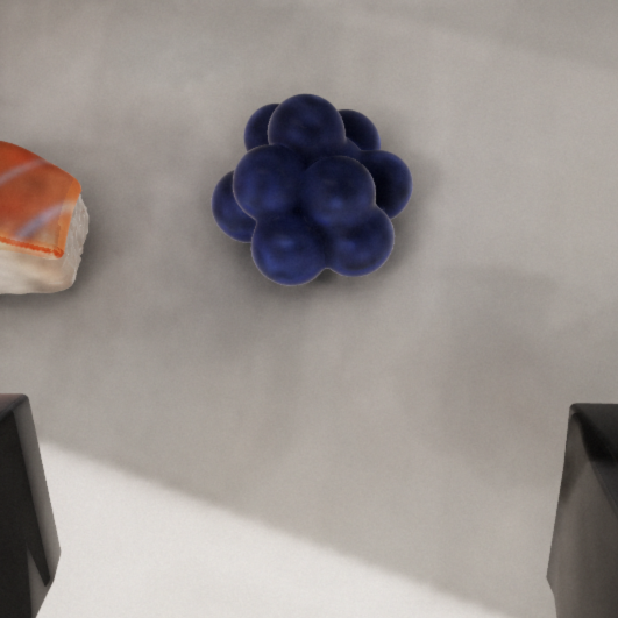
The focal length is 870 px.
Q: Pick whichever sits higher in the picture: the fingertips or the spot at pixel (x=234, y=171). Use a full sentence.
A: The spot at pixel (x=234, y=171) is higher in the picture.
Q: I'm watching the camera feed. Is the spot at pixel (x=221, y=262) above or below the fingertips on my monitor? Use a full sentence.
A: In the image, the spot at pixel (x=221, y=262) is above the fingertips.
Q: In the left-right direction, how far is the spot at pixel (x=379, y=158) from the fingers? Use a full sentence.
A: The TCP must translate sideways to align with the spot at pixel (x=379, y=158), by 0.3 inches right.
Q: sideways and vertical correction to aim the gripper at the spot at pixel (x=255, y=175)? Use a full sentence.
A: The sideways and vertical offset from the gripper's axis to the spot at pixel (x=255, y=175) is 0.7 inches left and 0.0 inches up.
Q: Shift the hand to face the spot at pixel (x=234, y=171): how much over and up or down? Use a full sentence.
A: The gripper is lined up with the spot at pixel (x=234, y=171) once it moves 0.9 inches left and 0.0 inches up.
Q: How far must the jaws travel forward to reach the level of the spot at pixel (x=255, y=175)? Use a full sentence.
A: For the fingertips to be even with the spot at pixel (x=255, y=175), the arm must advance 4.3 inches.
